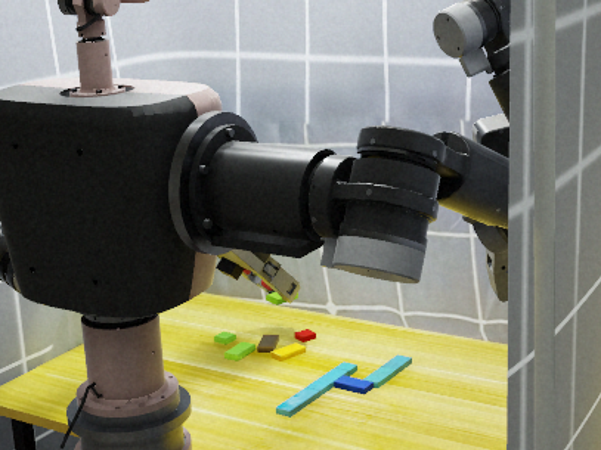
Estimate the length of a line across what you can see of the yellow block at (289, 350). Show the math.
Real size ≈ 6.5 cm
Endpoints: (271, 357), (304, 346)
Size in pixels = √((304 - 271)² + (357 - 346)²) = 35 px
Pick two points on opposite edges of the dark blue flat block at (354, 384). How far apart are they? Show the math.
Real size ≈ 6.4 cm
Endpoints: (335, 380), (372, 389)
Size in pixels = √((372 - 335)² + (389 - 380)²) = 38 px
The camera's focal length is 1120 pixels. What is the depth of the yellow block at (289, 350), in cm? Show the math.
Depth = focal length · real size / size in pixels = 1120 · 6.5 / 35 = 208.0 cm
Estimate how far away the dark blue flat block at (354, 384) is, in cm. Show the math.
Depth = focal length · real size / size in pixels = 1120 · 6.4 / 38 = 188.6 cm
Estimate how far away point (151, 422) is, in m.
1.429
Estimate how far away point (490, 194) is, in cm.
124.5
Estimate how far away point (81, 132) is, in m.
1.265
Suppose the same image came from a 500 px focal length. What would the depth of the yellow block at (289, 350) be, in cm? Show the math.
Depth = focal length · real size / size in pixels = 500 · 6.5 / 35 = 92.9 cm
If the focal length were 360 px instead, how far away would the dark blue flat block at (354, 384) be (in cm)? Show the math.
Depth = focal length · real size / size in pixels = 360 · 6.4 / 38 = 60.6 cm
